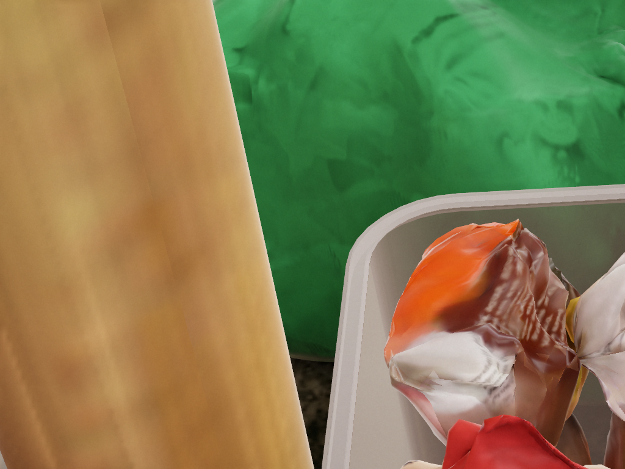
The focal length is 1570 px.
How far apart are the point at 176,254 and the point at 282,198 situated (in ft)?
1.489

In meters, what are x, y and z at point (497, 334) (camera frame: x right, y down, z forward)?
(0.095, 0.051, 0.802)

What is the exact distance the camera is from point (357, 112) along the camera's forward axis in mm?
923

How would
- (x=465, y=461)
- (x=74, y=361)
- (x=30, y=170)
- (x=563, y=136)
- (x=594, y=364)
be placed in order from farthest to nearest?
(x=563, y=136), (x=594, y=364), (x=465, y=461), (x=74, y=361), (x=30, y=170)

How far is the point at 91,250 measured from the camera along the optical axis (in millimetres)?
513

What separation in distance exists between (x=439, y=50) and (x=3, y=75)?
463 millimetres

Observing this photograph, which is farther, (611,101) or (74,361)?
(611,101)

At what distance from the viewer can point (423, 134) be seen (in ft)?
2.946

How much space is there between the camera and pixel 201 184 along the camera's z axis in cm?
52.7

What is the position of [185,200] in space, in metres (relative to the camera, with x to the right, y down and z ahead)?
(-0.042, -0.011, 0.524)

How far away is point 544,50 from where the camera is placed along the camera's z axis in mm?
916

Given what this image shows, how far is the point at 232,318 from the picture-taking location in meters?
0.562

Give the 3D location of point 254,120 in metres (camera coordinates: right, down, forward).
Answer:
(-0.035, -0.070, 0.962)

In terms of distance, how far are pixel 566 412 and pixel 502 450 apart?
4.98 inches

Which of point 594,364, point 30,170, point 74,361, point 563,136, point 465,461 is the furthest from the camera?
point 563,136

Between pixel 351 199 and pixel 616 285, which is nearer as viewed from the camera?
pixel 616 285

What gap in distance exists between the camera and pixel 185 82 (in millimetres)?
507

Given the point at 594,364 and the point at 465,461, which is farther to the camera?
the point at 594,364

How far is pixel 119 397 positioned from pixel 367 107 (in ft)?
1.318

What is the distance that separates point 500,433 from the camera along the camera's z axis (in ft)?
2.283

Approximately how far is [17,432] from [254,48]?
43.0 cm

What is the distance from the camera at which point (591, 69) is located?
2.999ft

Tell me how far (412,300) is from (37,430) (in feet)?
0.972
